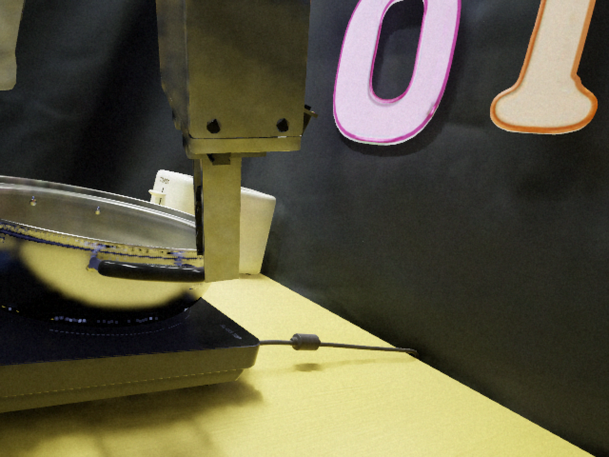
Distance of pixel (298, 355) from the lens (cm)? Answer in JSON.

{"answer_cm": 59.0}

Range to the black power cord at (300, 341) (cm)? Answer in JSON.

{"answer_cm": 54.3}

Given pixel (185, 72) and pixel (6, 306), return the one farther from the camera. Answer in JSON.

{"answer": "pixel (6, 306)"}

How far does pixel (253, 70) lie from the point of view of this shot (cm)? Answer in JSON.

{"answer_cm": 16.7}

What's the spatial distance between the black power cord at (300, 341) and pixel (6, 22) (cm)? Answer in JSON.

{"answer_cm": 40.8}

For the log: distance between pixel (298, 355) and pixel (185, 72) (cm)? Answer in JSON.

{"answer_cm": 47.7}

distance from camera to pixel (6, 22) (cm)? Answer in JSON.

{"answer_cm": 31.9}

